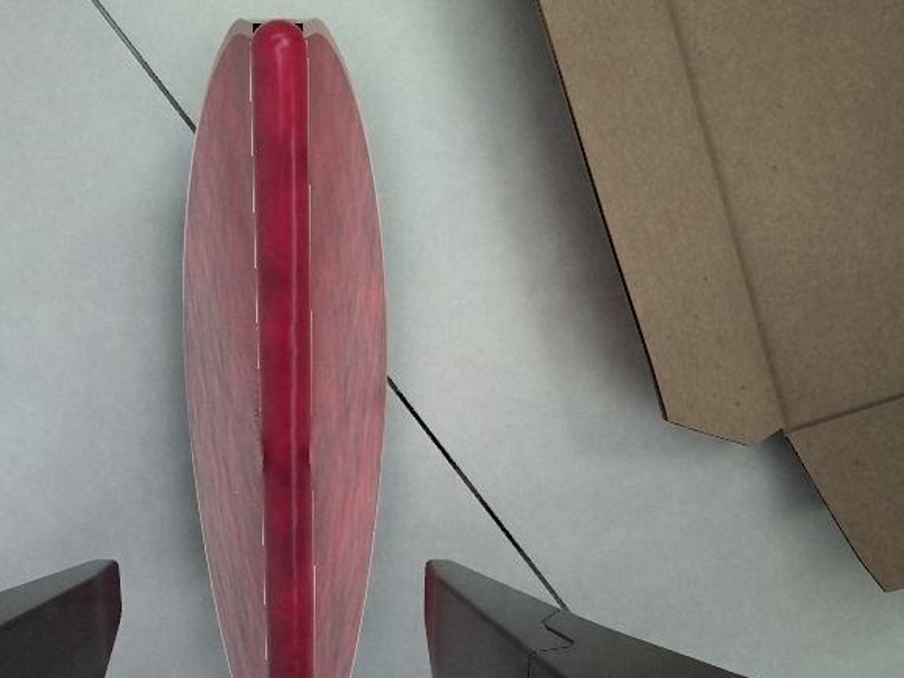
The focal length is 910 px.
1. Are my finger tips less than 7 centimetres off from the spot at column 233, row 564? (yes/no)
yes
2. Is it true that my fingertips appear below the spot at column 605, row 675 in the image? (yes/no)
no
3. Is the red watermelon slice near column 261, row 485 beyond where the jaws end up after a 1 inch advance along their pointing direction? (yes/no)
no
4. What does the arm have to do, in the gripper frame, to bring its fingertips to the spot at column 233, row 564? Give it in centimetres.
left: 1.0, down: 1.4, forward: 2.9
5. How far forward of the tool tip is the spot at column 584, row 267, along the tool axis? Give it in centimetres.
7.0
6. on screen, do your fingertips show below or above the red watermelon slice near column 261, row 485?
below
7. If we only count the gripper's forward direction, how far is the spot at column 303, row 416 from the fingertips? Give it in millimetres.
10
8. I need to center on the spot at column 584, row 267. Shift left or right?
right
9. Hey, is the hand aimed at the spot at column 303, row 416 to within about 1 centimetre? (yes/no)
no
